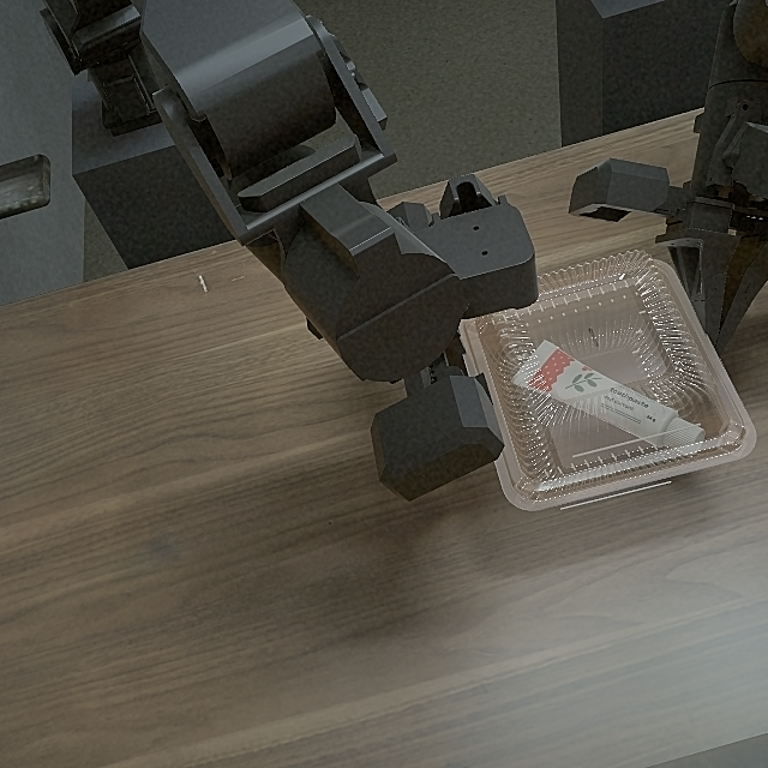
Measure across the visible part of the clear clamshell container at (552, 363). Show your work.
Actual size ≈ 13.6 cm
Opposite edges: (572, 267), (638, 490)
Size in pixels = √((638 - 572)² + (490 - 267)²) = 233 px
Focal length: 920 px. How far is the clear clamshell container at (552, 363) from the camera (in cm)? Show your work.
Distance = focal length · actual size / size in pixels = 920 · 13.6 / 233 = 53.7 cm
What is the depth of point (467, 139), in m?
2.081
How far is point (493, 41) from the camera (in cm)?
227.5
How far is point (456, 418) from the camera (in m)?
0.439
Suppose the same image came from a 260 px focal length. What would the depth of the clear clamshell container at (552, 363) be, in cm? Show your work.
Distance = focal length · actual size / size in pixels = 260 · 13.6 / 233 = 15.2 cm
